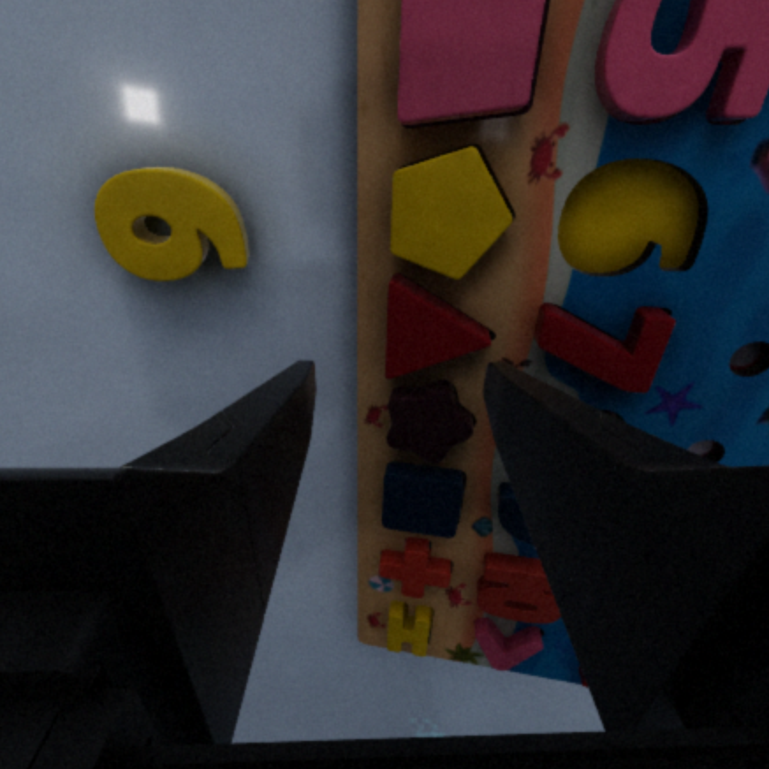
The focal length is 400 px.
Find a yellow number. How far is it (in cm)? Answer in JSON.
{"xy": [129, 196], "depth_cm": 10.6}
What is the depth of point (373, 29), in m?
0.102
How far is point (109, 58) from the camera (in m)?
0.102
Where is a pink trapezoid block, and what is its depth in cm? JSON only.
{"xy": [463, 37], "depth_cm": 9.5}
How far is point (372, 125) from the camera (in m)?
0.112
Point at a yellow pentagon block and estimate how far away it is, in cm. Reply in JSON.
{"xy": [432, 196], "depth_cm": 11.1}
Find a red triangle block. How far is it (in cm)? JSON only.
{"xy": [417, 342], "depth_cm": 13.2}
